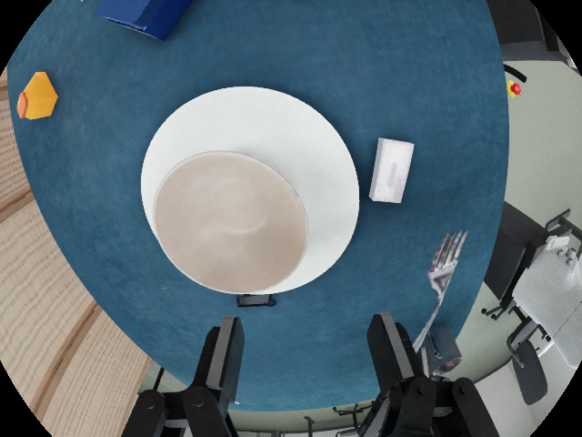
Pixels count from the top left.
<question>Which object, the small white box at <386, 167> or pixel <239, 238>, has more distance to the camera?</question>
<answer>Pixel <239, 238> is deeper.</answer>
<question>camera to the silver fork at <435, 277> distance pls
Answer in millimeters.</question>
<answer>Maybe 135 millimeters.</answer>
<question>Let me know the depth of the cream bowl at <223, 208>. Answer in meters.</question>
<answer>Estimated at 0.201 meters.</answer>
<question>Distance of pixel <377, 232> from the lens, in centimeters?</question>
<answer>Depth: 22.3 centimeters.</answer>
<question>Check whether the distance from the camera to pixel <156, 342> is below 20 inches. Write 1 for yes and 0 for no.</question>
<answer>1</answer>
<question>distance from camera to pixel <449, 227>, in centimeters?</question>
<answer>Pixel <449, 227> sits about 22.1 centimeters away.</answer>
